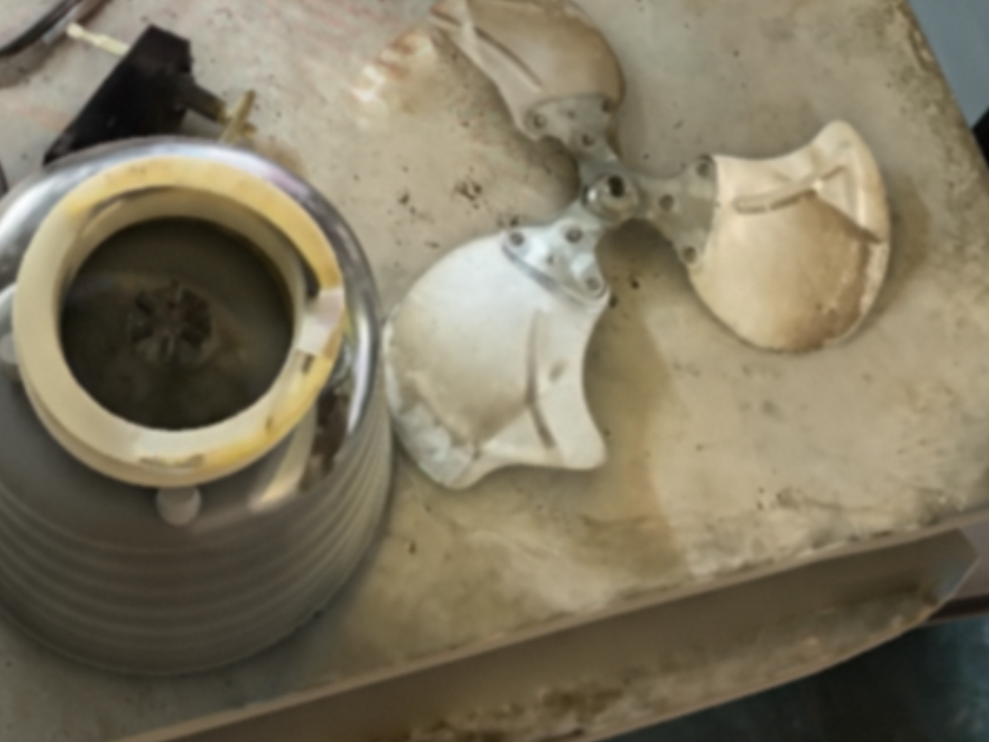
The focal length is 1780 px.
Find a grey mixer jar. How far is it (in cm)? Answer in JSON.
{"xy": [127, 531], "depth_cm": 55.7}
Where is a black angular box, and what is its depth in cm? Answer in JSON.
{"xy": [134, 96], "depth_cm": 73.0}
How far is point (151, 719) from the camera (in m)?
0.660
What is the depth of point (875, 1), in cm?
84.3
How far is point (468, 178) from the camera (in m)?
0.776
